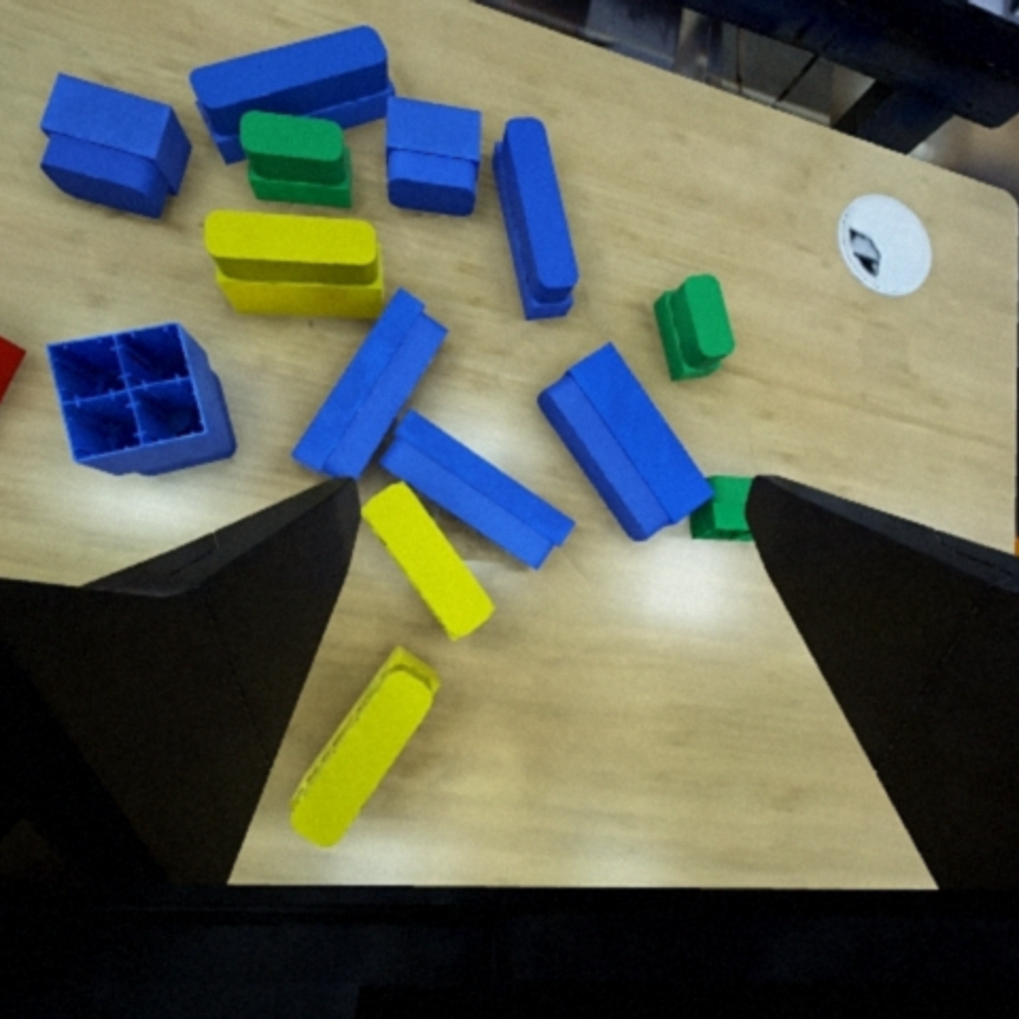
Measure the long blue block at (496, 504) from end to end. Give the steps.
Real span ~ 12.4 cm
Endpoints: (396, 437), (559, 547)
Span in pixels = sqrt((559 - 396)**2 + (547 - 437)**2) = 197 px
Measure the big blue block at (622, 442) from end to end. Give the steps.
Real span ~ 12.6 cm
Endpoints: (570, 367), (677, 522)
Span in pixels = sqrt((677 - 570)**2 + (522 - 367)**2) = 188 px
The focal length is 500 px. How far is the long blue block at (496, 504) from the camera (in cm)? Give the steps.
Distance from the camera = focal length * real span / span in pixels = 500 * 12.4 / 197 = 31.5 cm
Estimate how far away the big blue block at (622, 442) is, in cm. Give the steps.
Distance from the camera = focal length * real span / span in pixels = 500 * 12.6 / 188 = 33.5 cm
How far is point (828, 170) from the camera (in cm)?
43.6
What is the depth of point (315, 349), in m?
0.34
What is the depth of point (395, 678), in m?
0.27
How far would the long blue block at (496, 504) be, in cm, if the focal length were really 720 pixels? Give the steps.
Distance from the camera = focal length * real span / span in pixels = 720 * 12.4 / 197 = 45.3 cm
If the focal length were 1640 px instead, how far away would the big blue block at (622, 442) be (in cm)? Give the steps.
Distance from the camera = focal length * real span / span in pixels = 1640 * 12.6 / 188 = 109.9 cm
